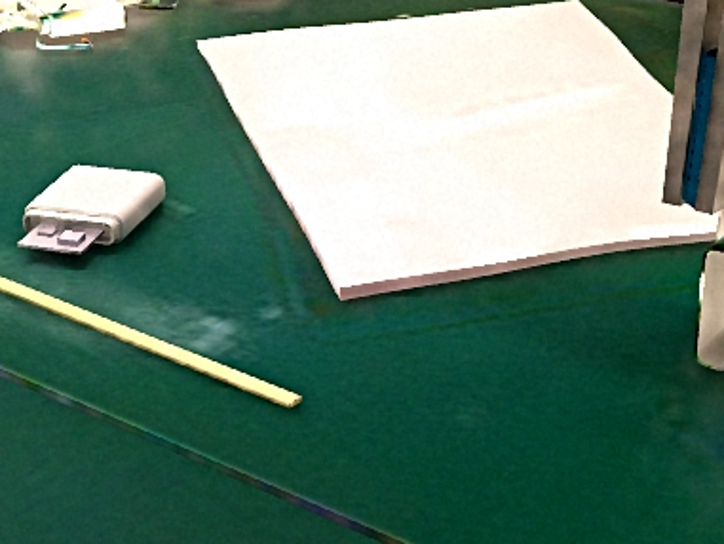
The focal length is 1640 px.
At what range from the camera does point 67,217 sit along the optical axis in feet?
1.972

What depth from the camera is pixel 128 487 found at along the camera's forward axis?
0.468m

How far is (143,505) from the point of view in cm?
46.0

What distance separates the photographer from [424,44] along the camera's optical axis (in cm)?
78.2

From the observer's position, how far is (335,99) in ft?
2.362

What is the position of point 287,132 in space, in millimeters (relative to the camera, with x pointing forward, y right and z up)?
(687, -31, 58)

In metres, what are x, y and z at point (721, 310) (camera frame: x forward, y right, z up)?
(0.524, 0.113, -0.012)

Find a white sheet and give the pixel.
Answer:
(508, 90)

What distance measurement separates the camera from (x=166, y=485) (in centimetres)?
46.8

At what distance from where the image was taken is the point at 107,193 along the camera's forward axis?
0.616 m

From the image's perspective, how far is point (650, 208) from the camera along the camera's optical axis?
2.006 feet
